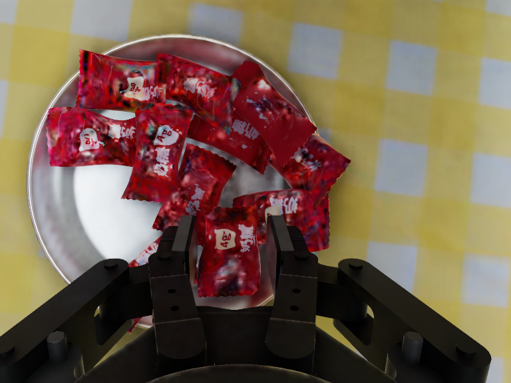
How far is the surface at (154, 125) from the tool's pointing line, up or down, in the wrist camera image? Answer in a sentence.
Answer: For the arm to point straight at the surface at (154, 125), its up/down shift in the gripper's own frame is 4.6 cm up.
Am I to the right of the surface at (154, 125), meaning I should slide left?
Answer: Yes
Say whether the arm needs to shift left or right to align with the surface at (271, 155). Answer in a sentence.
Answer: From the hand's current position, the surface at (271, 155) is to the right.
